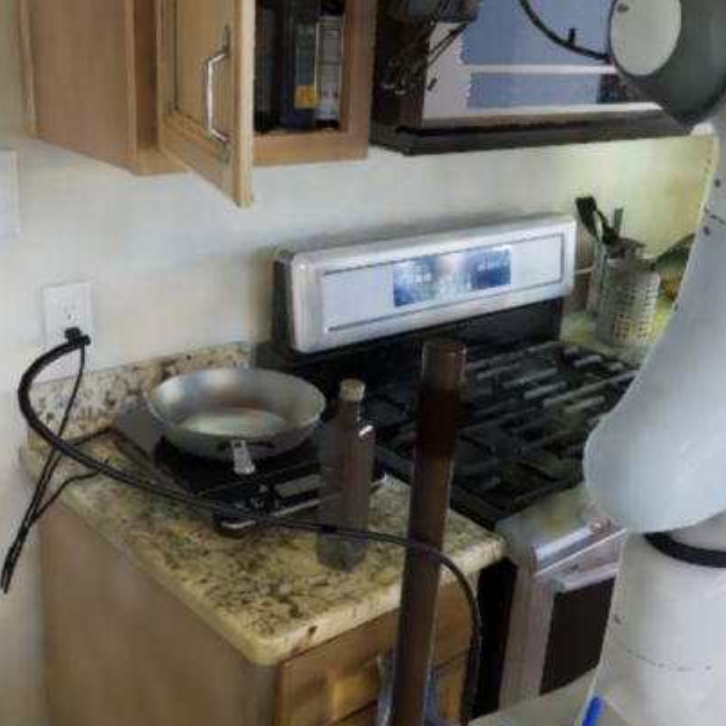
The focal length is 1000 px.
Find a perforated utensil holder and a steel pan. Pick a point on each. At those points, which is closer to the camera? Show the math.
Perforated utensil holder: pixel (613, 281), depth ~ 221.5 cm
Steel pan: pixel (236, 421), depth ~ 157.4 cm
Compare the depths: 157.4 < 221.5
Closer: steel pan
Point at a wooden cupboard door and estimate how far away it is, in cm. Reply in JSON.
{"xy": [185, 40], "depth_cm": 110.7}
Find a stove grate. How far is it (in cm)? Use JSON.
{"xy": [574, 407], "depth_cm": 185.1}
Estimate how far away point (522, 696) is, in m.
1.503
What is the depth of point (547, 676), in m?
1.538
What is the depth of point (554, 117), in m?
1.595
